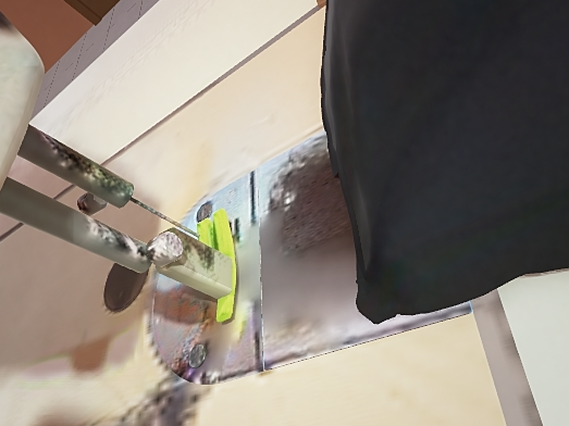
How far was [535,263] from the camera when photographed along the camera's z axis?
0.264ft

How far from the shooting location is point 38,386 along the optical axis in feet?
0.559

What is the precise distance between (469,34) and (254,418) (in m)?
0.092

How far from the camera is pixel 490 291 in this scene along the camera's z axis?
8.4 centimetres

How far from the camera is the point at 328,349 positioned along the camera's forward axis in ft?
0.330

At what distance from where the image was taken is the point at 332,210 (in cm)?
11.8

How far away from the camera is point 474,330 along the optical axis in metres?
0.084

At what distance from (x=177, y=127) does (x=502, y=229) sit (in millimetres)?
141

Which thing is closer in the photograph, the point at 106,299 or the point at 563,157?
the point at 563,157

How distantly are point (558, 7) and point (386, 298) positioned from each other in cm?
5.8

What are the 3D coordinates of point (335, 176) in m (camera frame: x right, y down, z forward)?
(0.013, -0.009, 0.122)

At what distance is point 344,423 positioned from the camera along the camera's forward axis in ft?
0.299

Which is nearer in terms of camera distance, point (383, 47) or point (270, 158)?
point (383, 47)

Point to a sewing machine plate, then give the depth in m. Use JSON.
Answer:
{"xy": [302, 237], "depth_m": 0.120}

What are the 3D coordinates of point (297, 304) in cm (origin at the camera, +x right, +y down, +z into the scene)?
(0.3, 2.2, 11.1)

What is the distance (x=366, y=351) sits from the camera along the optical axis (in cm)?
9.5

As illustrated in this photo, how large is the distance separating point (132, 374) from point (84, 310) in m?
0.047

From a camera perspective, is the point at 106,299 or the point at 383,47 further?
the point at 106,299
